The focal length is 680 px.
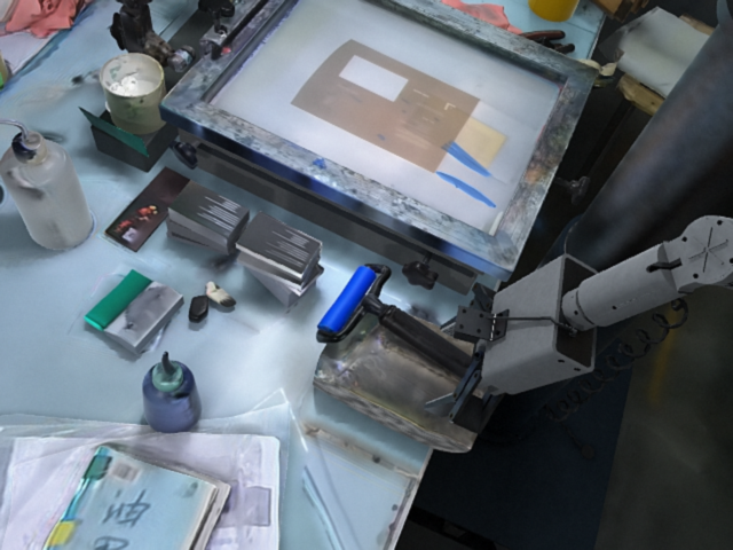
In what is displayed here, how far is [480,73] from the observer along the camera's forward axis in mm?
1024

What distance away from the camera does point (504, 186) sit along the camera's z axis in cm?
92.5

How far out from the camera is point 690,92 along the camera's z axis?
64.9 cm

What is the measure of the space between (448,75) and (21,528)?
2.624ft

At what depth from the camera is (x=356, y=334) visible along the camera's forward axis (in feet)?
2.76

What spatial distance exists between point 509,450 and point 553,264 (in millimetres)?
860

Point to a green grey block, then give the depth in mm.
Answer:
(132, 299), 864 mm

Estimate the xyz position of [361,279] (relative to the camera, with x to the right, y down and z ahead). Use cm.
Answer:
(-0.6, 0.5, 84.4)

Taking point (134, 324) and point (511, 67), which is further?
point (511, 67)

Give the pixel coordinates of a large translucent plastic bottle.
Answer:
[55,206]

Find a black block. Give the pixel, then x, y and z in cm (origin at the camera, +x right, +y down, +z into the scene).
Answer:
(198,301), at (-21.2, 3.4, 86.7)

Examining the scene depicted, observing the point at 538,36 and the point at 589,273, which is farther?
the point at 538,36

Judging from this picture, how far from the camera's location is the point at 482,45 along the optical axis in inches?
40.60

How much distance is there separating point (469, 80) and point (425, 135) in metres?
0.13

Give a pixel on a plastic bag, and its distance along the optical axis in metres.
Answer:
(250, 450), 0.785 metres

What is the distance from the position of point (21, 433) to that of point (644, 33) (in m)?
1.44

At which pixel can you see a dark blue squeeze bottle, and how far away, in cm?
[180,401], 72.9 cm

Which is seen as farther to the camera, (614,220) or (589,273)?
(614,220)

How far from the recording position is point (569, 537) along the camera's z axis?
1286mm

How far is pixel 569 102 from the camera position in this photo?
982mm

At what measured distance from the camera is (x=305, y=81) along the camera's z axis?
3.182ft

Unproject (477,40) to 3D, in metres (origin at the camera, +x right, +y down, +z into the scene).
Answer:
(0.166, -0.352, 1.029)
